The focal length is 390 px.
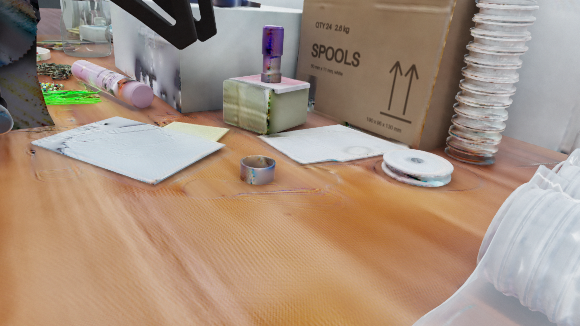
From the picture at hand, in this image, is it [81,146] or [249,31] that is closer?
[81,146]

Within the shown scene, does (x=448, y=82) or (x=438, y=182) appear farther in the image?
(x=448, y=82)

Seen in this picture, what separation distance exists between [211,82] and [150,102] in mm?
74

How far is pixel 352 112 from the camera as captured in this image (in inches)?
16.91

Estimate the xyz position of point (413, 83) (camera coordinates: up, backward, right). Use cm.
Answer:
(7.4, -36.5, 11.5)

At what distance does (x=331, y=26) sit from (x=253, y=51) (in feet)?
0.308

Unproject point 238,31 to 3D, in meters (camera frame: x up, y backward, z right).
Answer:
(0.148, -0.437, -0.058)

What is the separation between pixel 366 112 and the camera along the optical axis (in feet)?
1.359

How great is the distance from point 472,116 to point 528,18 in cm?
8.6

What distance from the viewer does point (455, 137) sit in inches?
14.24

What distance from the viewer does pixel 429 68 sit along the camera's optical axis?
0.349 m

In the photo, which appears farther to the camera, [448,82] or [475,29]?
[448,82]

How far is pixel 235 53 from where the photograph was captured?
44.4 centimetres

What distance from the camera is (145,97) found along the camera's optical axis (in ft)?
1.433

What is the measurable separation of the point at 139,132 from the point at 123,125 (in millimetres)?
27

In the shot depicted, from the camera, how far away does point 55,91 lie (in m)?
0.457

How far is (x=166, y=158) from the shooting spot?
30.9 centimetres
